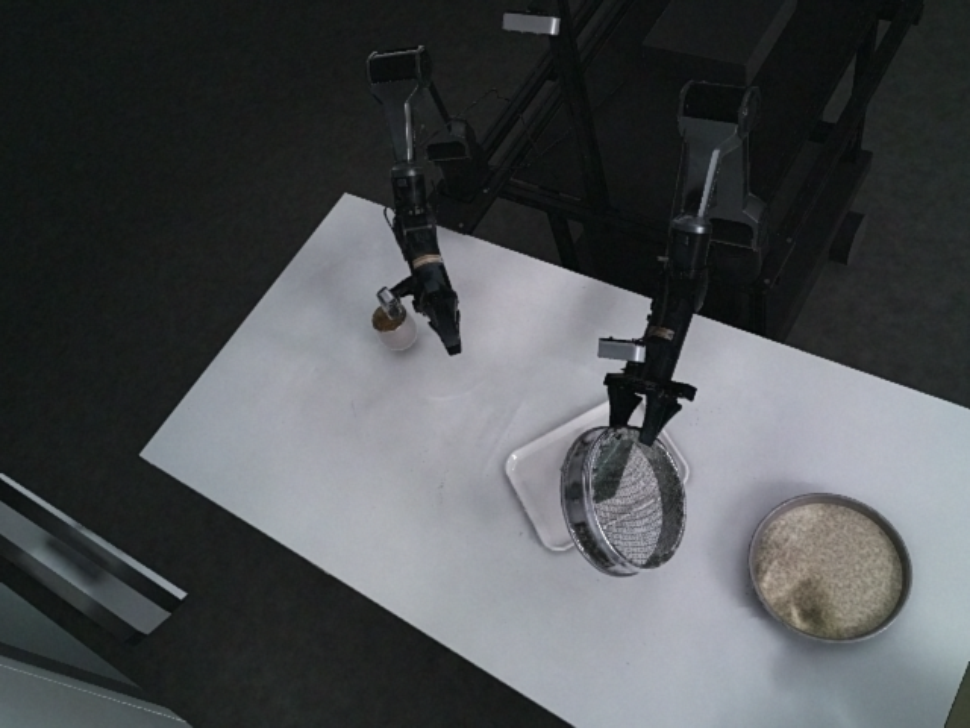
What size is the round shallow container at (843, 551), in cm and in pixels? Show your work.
True span ≈ 21.2 cm
Edge pixels: (829, 493), (829, 642)
Span in pixels = 642 - 493 = 149 px
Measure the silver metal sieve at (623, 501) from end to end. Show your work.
True span ≈ 20.4 cm
Edge pixels: (623, 424), (623, 577)
Span in pixels = 577 - 424 = 153 px
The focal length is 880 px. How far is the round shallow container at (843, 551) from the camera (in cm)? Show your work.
Distance from the camera = focal length * true span / span in pixels = 880 * 21.2 / 149 = 125.2 cm
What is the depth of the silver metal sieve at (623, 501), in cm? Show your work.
Distance from the camera = focal length * true span / span in pixels = 880 * 20.4 / 153 = 117.3 cm
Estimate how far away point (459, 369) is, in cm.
160.9
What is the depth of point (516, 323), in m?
1.628
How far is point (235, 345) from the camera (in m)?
1.778
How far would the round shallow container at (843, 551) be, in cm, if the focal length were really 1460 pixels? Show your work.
Distance from the camera = focal length * true span / span in pixels = 1460 * 21.2 / 149 = 207.7 cm
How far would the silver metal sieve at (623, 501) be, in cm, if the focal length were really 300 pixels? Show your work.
Distance from the camera = focal length * true span / span in pixels = 300 * 20.4 / 153 = 40.0 cm
